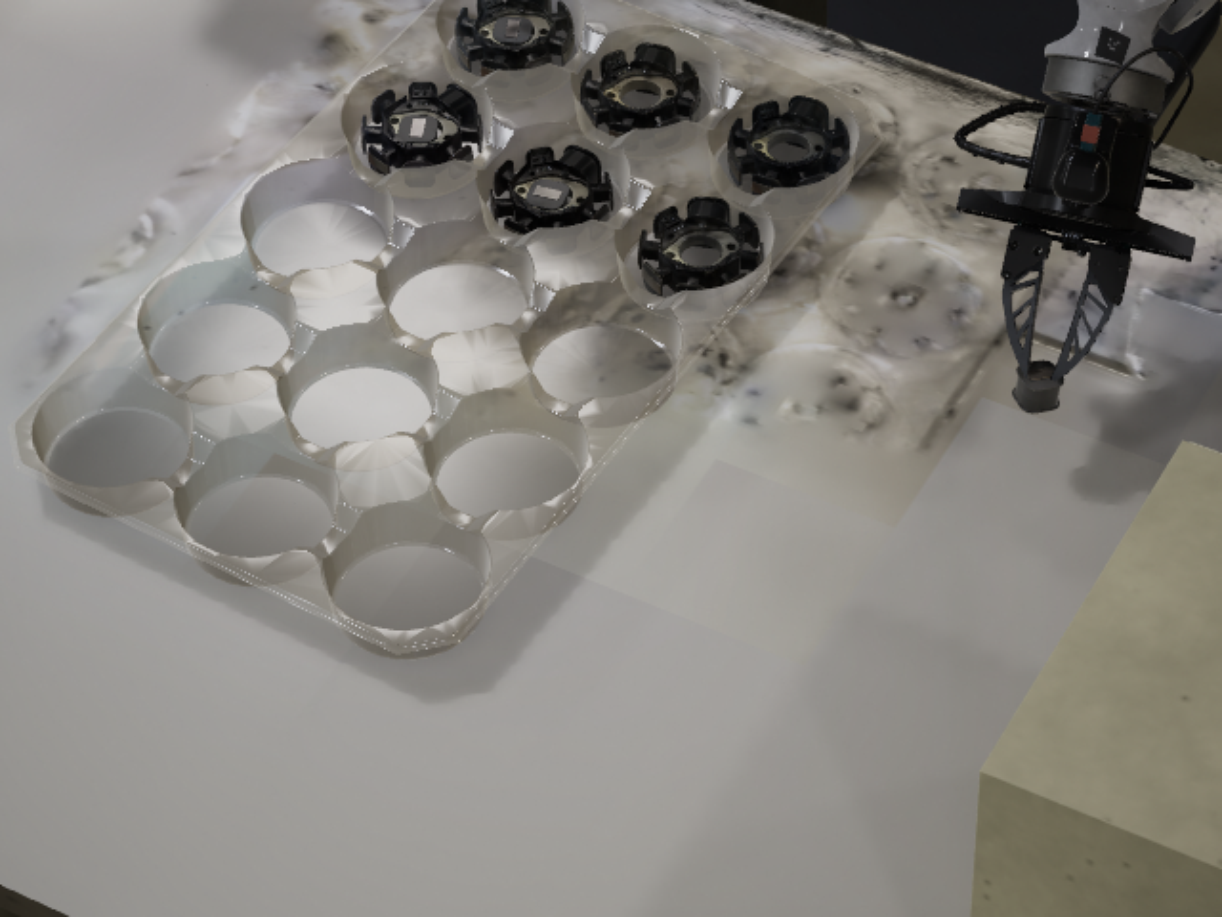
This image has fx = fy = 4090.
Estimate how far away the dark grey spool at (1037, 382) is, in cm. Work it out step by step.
Actual span: about 3.6 cm
Endpoints: (1032, 414), (1042, 359)
Span in the image = sqrt((1042 - 1032)^2 + (414 - 359)^2) = 56 px
Depth = focal length * actual span / span in the image = 4090 * 3.6 / 56 = 262.9 cm
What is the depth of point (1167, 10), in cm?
254.0
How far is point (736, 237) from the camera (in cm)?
273.5
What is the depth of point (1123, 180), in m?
2.54
